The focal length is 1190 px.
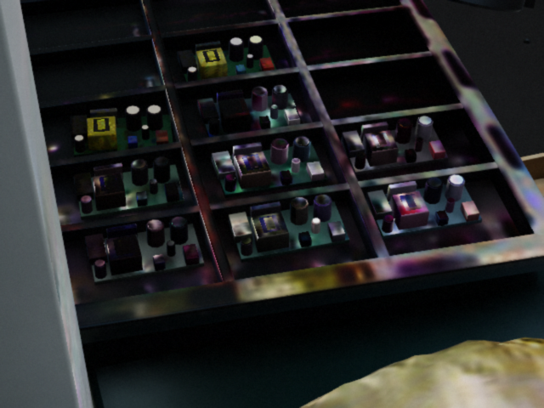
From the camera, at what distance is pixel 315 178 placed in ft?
2.832

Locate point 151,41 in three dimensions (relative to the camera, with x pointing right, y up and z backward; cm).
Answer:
(-9.8, 13.2, -96.8)

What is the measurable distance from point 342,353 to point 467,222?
0.128m

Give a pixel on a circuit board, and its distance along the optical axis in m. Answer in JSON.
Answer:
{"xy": [413, 211], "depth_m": 0.820}

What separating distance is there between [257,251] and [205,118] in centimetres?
14.4

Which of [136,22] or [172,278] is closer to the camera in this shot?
[172,278]

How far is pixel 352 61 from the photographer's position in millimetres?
948

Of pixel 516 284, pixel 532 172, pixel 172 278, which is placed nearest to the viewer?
pixel 172 278

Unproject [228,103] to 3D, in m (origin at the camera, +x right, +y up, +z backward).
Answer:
(-0.033, 0.076, -0.903)

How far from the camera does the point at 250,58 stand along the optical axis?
0.956 meters

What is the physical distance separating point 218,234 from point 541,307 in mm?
241

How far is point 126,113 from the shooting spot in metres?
0.894

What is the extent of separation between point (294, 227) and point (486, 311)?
15.1 centimetres

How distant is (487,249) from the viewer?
796 mm

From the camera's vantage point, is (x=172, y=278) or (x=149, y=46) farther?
(x=149, y=46)

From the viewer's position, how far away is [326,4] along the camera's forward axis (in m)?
1.038

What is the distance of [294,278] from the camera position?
77.4 centimetres

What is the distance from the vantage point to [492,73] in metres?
1.686
